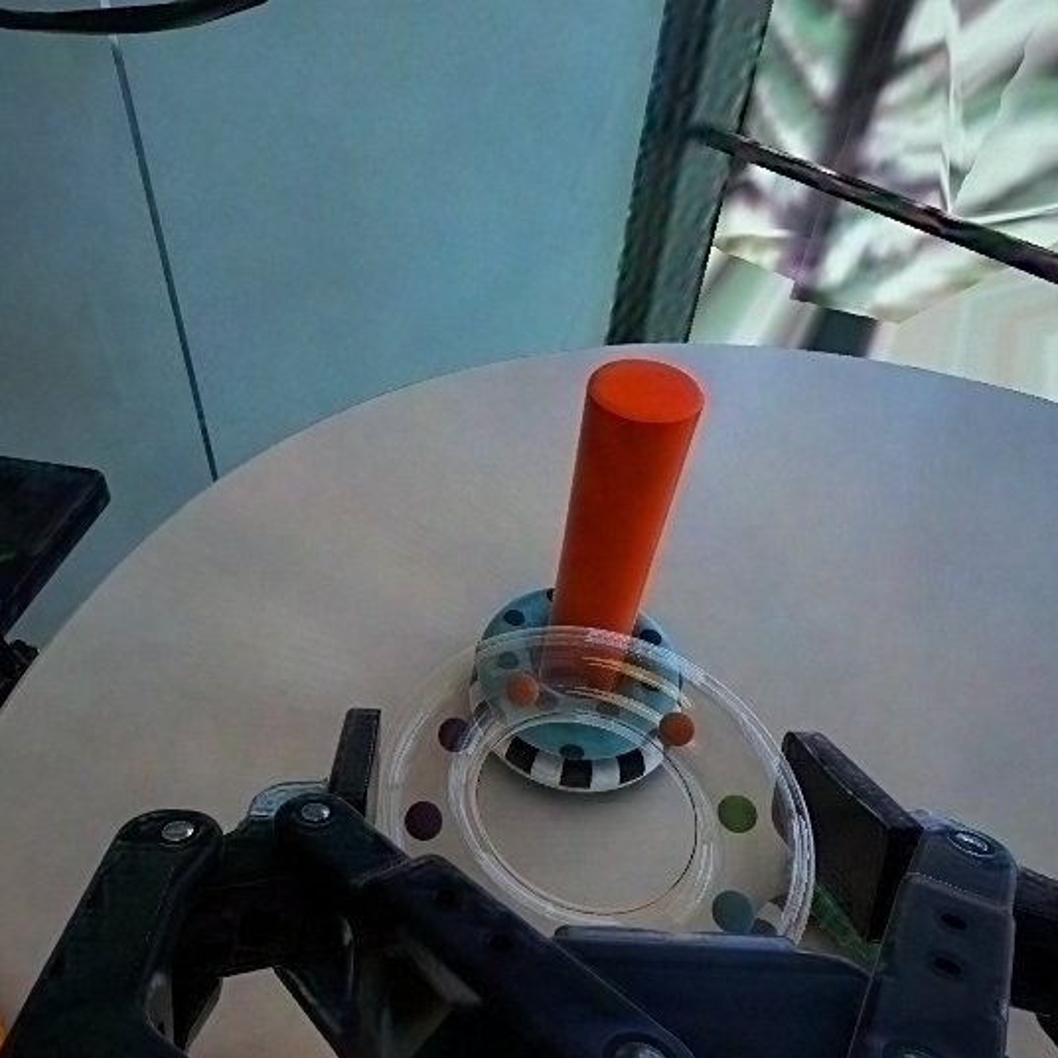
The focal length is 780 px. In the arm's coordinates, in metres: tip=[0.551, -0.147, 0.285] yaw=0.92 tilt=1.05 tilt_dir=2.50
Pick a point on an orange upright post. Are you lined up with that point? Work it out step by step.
Orange upright post: at (604, 529)
Spot straight below the gripper: (501, 1008)
Gap right in the image ≈ 0.033 m
Gap up in the image ≈ 0.126 m
Image right, in the arm's axes = (cos(yaw), sin(yaw)) = (cos(0.92), sin(0.92)) = (0.606, 0.796)
Image up, in the arm's axes = (-sin(yaw), cos(yaw)) = (-0.796, 0.606)
Move = gap right × image right + gap up × image up = 0.033 × (0.606, 0.796) + 0.126 × (-0.796, 0.606) = (-0.080, 0.103) m
Target = tip + move = (0.551, -0.147) + (-0.080, 0.103) = (0.471, -0.044) m
Distance to move = √((-0.080)² + 0.103²) = 0.130 m
Lined up (within 0.02 m)? 0.130 ≥ 0.02, so no
